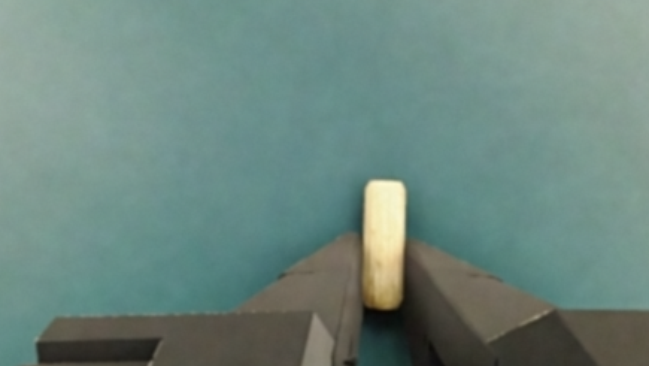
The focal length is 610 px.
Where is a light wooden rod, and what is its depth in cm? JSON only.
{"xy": [390, 212], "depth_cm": 12.2}
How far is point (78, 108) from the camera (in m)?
0.132
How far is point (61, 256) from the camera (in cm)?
12.8
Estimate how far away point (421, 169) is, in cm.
13.1
